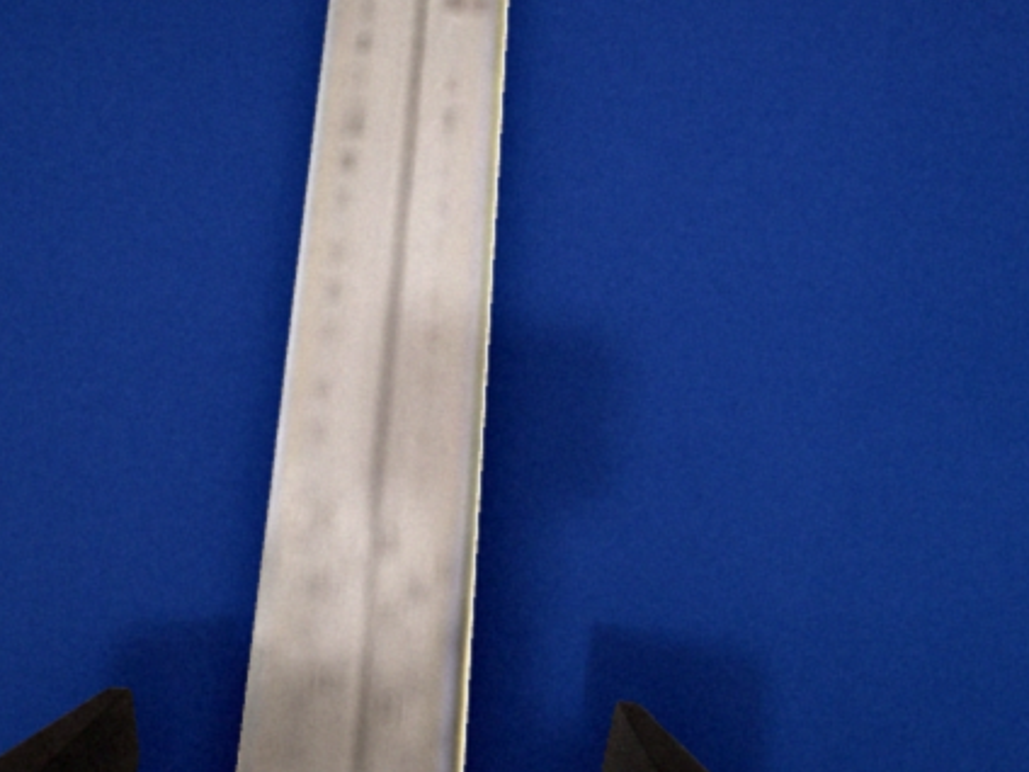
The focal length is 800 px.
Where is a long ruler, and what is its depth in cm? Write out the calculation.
Location: (377, 297)
Endpoints: (279, 424), (482, 436)
Size in the image = sqrt((482 - 279)^2 + (436 - 424)^2) = 203 px
True size ≈ 3.7 cm
Distance = focal length * true size / size in the image = 800 * 3.7 / 203 = 14.6 cm
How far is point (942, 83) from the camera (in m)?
0.18
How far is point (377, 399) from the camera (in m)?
0.15
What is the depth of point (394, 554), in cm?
14.1
